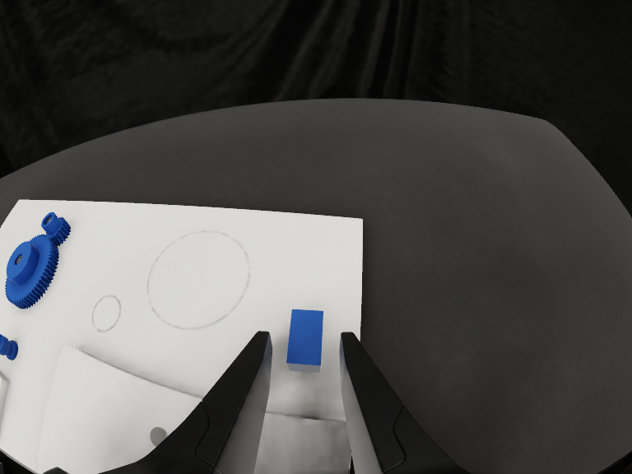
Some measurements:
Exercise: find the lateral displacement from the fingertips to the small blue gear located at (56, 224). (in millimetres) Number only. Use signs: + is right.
-194
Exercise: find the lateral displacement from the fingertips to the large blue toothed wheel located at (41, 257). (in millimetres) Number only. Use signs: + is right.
-198
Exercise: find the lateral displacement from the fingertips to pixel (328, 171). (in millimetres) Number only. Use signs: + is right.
+13
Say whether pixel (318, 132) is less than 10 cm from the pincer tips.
no
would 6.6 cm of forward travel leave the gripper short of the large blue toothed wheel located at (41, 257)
no
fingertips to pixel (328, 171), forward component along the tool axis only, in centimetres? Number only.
14.0
